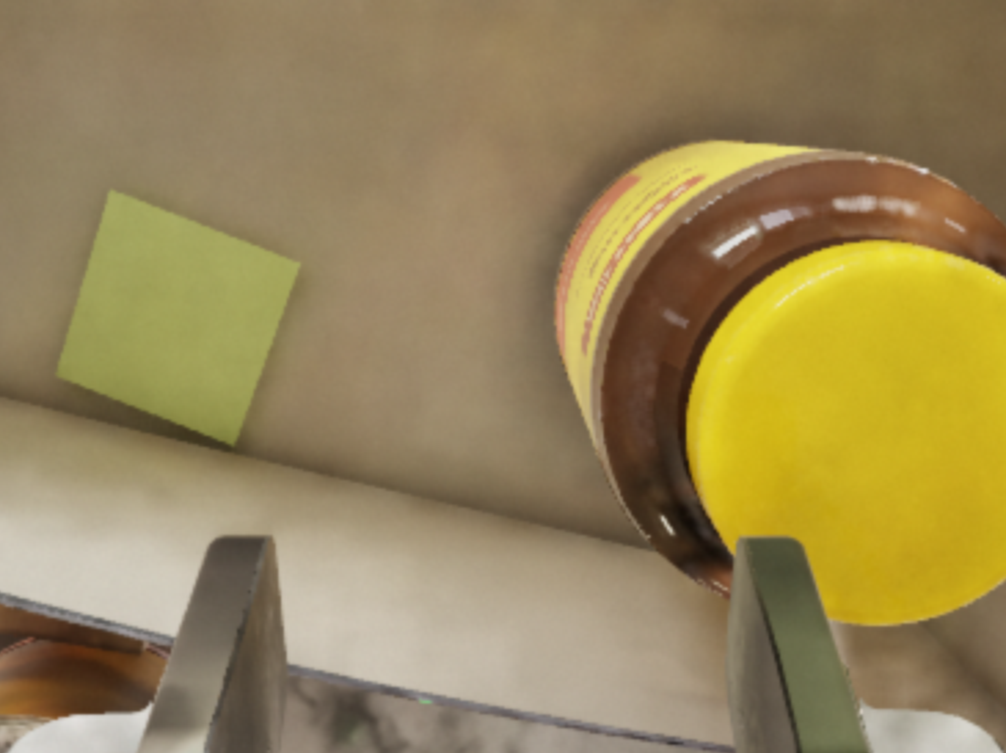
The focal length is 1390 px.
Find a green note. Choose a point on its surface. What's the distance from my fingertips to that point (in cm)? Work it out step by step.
Where the fingertips would meet: pixel (510, 593), depth ≈ 15.7 cm
Green note: pixel (150, 313), depth ≈ 35.1 cm
Forward = object depth - fingertip depth = 35.1 - 15.7 = 19.4 cm
Right of the fingertips ≈ -9.2 cm
Down from the fingertips ≈ -5.7 cm
Distance = sqrt(forward^2 + right^2 + down^2) = sqrt(19.4^2 + (-9.2)^2 + (-5.7)^2) = 22.2 cm
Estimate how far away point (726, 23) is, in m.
0.340
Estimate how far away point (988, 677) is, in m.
0.327
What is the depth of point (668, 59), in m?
0.342
